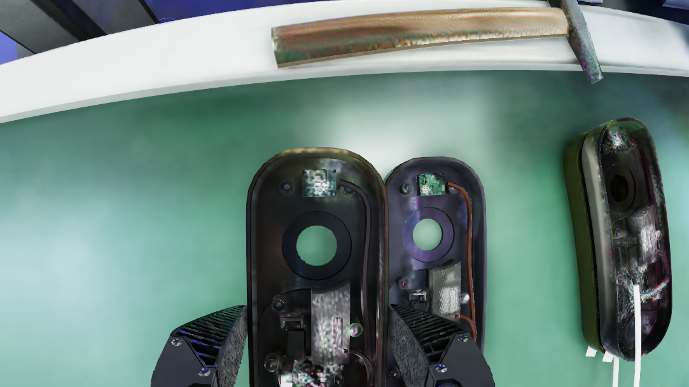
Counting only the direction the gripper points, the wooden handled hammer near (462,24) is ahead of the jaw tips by six centimetres.
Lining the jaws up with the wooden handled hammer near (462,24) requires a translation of ten centimetres to the right and seventeen centimetres up.
